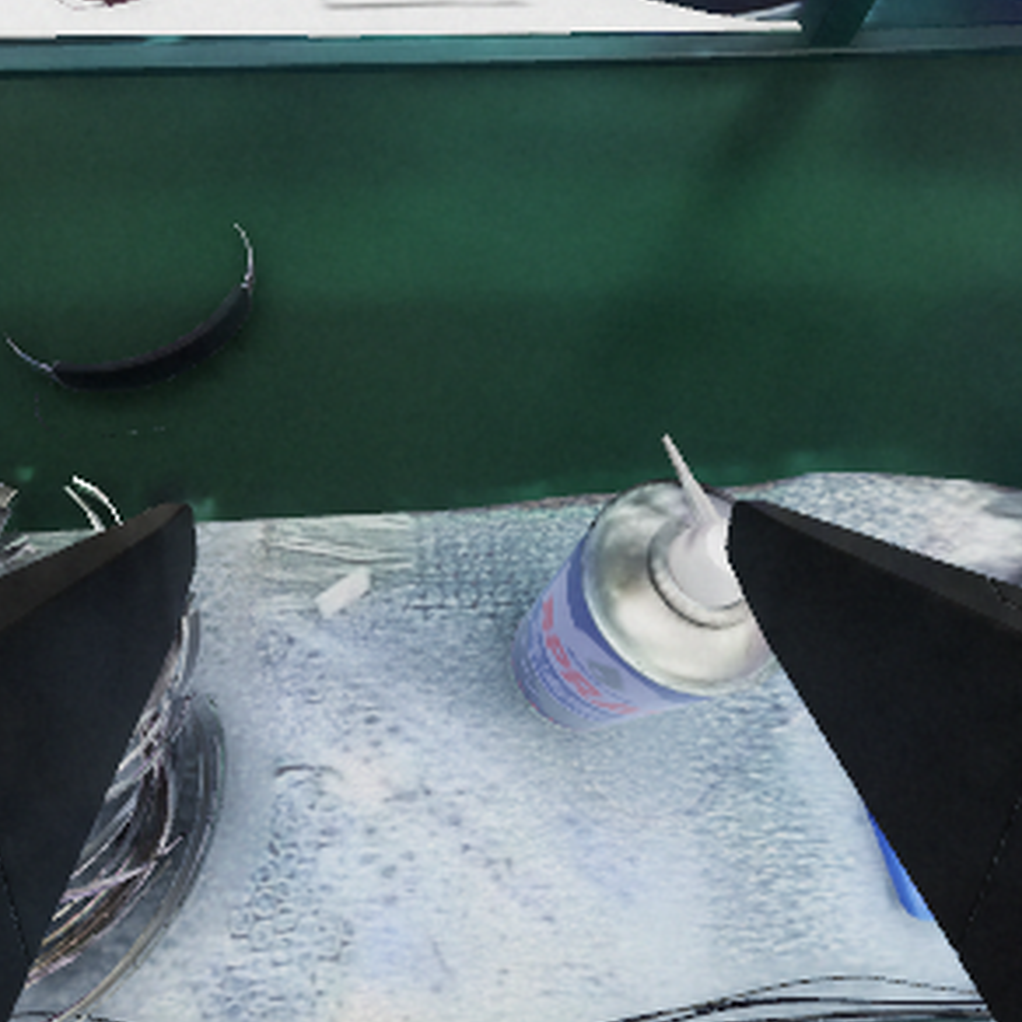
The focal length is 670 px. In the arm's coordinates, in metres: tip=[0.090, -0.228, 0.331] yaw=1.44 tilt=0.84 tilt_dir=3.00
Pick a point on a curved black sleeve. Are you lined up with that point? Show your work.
Curved black sleeve: at (222, 330)
Where the gripper would land if lowered straight down: (423, 701)
Gap right in the image ~ -0.128 m
Gap up in the image ~ 0.227 m
Image right, in the arm's axes = (cos(yaw), sin(yaw)) = (cos(1.44), sin(1.44)) = (0.130, 0.991)
Image up, in the arm's axes = (-sin(yaw), cos(yaw)) = (-0.991, 0.130)
Move = gap right * image right + gap up * image up = -0.128 * (0.130, 0.991) + 0.227 * (-0.991, 0.130) = (-0.242, -0.097) m
Goal = tip + move = (0.090, -0.228) + (-0.242, -0.097) = (-0.152, -0.325) m
Distance to move = sqrt((-0.242)**2 + (-0.097)**2) = 0.261 m
Lined up (within 0.02 m)? 0.261 >= 0.02, so no
